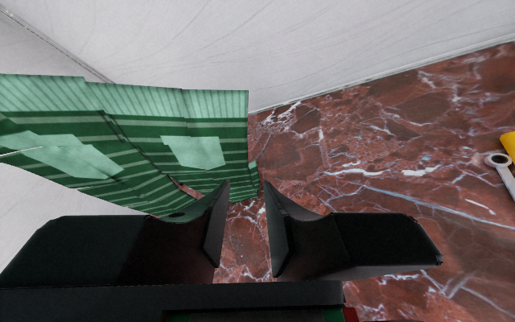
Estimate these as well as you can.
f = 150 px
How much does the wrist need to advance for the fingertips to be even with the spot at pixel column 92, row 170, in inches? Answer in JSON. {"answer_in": 2.1}
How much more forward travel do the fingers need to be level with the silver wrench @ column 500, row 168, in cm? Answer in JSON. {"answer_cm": 5.8}
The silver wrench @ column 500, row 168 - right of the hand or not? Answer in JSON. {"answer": true}
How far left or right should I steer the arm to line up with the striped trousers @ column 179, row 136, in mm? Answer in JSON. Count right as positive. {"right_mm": -87}
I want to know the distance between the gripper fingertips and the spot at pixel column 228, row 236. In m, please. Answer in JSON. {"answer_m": 0.364}
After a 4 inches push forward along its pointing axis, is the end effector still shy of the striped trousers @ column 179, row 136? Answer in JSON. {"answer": false}
